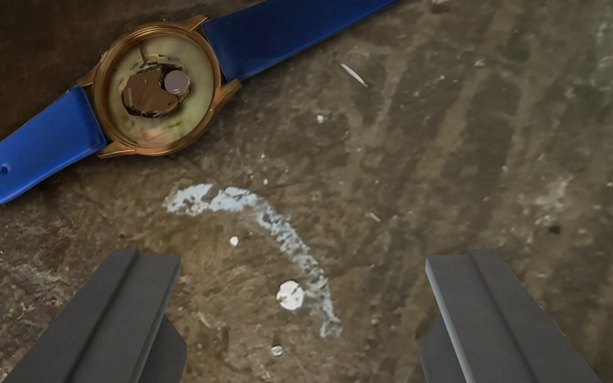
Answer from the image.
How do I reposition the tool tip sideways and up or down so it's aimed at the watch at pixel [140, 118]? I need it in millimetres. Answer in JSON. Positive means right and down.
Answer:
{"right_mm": -47, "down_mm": -15}
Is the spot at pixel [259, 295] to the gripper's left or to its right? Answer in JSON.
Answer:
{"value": "left"}
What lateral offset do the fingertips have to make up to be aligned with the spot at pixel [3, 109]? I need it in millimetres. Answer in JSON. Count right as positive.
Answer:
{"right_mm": -93}
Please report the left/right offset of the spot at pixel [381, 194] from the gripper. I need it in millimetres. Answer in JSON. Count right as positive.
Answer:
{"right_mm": 21}
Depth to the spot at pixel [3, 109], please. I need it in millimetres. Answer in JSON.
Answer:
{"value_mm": 210}
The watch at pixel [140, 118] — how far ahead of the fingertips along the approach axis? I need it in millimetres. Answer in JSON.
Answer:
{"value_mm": 80}
